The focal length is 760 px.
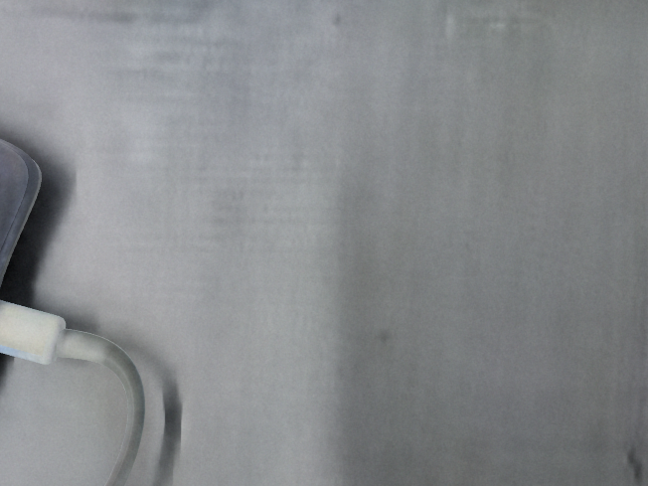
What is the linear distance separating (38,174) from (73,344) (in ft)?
0.126

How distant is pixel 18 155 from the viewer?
164 mm

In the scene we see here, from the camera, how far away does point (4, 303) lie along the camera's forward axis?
0.167 meters

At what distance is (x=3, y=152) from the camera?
16.3cm

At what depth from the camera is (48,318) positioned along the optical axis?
16.6cm

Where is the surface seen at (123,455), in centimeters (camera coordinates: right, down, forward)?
(-4.3, 4.5, 16.2)

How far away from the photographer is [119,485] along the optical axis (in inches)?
6.33

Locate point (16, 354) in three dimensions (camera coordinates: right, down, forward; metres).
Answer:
(-0.067, 0.024, 0.166)

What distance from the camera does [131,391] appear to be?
16.5 centimetres

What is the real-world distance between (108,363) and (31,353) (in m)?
0.017

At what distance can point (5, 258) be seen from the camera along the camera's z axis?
168 millimetres

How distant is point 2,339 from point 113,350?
0.024 meters

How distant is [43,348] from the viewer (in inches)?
6.52

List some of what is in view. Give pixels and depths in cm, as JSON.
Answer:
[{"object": "white charging cable", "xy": [40, 333], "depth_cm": 16.5}]
